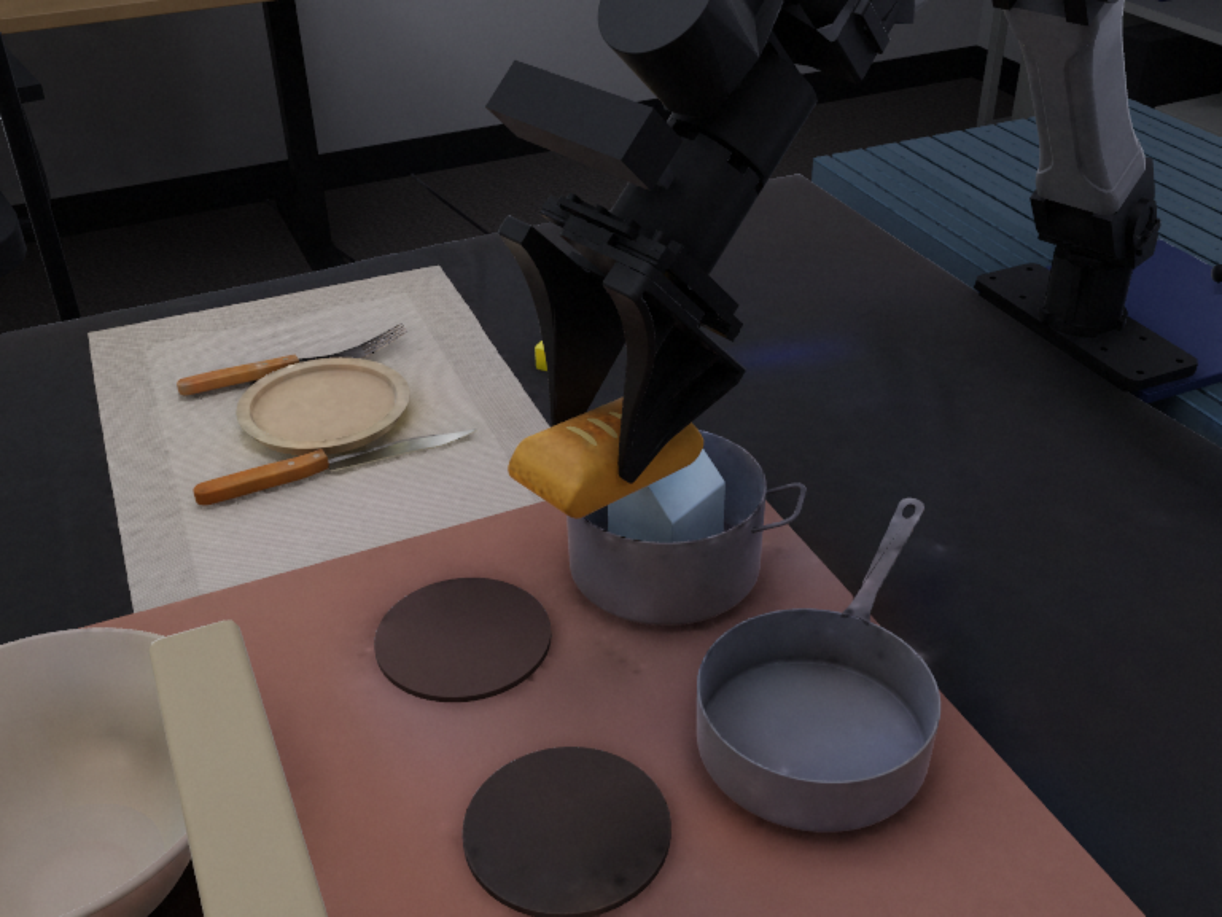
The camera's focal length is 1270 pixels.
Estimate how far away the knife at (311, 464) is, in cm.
90.6
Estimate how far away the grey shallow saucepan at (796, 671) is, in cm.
62.9
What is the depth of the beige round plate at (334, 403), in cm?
96.9
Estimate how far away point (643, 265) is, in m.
0.551
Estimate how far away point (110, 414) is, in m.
0.985
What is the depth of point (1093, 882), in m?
0.572
